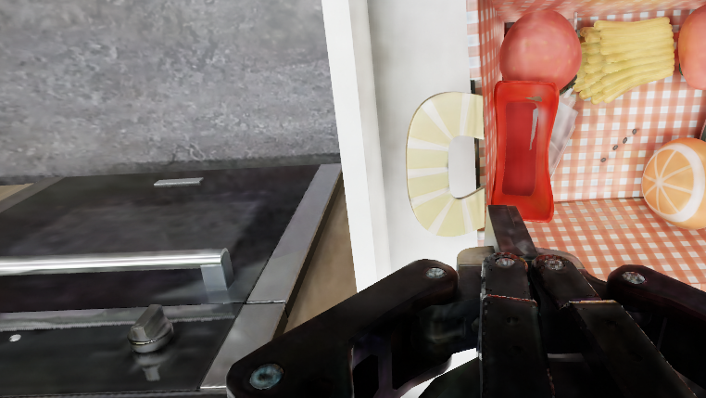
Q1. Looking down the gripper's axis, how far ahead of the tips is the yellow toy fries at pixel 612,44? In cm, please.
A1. 17.1 cm along the approach axis.

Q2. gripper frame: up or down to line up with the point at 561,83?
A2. The gripper should go up.

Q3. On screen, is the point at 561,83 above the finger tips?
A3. Yep.

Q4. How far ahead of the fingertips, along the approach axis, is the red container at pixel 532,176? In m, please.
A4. The red container at pixel 532,176 is 0.161 m ahead.

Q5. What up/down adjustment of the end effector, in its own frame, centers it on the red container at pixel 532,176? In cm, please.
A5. Go 3.9 cm down.

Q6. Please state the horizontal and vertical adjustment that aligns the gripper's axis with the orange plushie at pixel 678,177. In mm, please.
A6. You'd move 136 mm right and 32 mm down.

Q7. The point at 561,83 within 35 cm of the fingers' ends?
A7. Yep.

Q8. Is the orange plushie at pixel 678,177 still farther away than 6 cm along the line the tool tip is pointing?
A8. Yep.

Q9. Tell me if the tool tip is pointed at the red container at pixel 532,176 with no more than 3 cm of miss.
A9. Nope.

